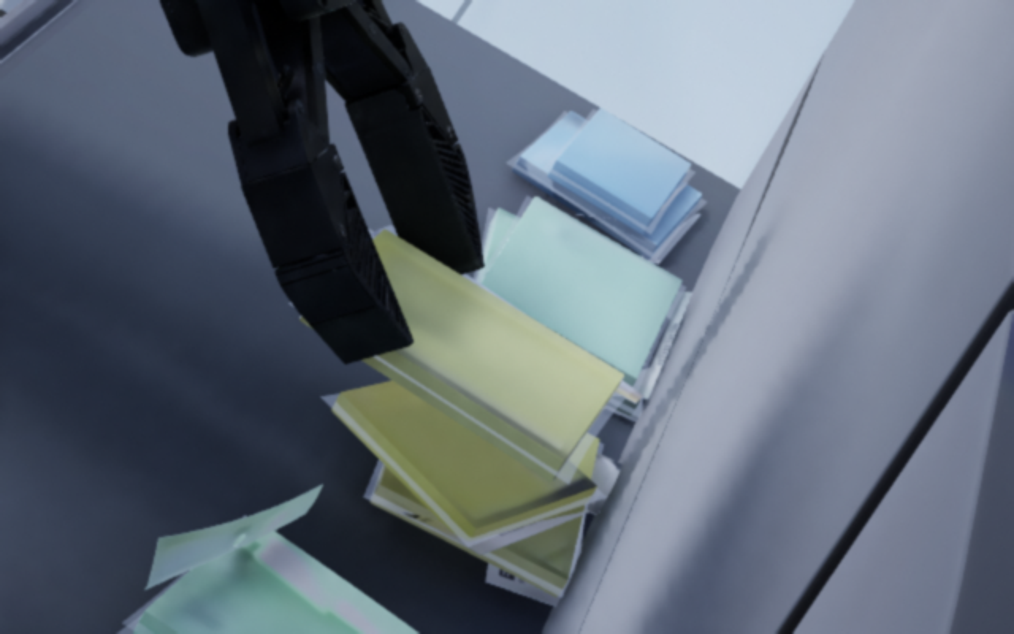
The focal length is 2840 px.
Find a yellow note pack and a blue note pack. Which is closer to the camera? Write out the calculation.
Yellow note pack: at (518, 371), depth ~ 99.1 cm
Blue note pack: at (642, 165), depth ~ 131.6 cm
Compare the depths: 99.1 < 131.6
Closer: yellow note pack
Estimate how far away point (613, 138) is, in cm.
132.5
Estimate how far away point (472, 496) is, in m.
1.007
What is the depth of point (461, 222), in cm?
102.4
